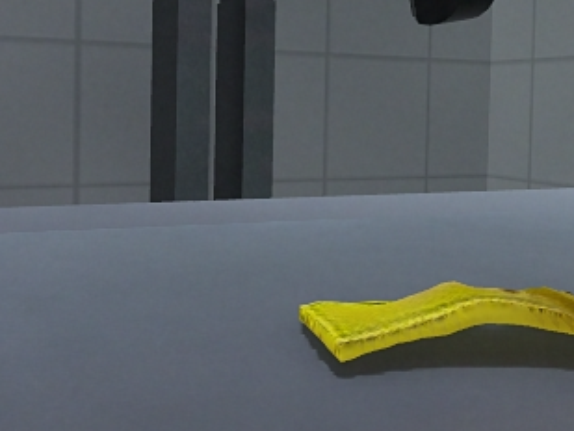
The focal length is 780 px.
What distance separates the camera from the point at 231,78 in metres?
1.001

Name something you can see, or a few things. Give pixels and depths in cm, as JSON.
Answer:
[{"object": "yellow candy packet", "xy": [368, 320], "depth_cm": 14.6}]

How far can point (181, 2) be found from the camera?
35.88 inches

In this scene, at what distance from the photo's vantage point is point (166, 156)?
37.69 inches

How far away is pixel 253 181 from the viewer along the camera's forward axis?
100.1 centimetres

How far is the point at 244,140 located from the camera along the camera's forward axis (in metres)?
0.985
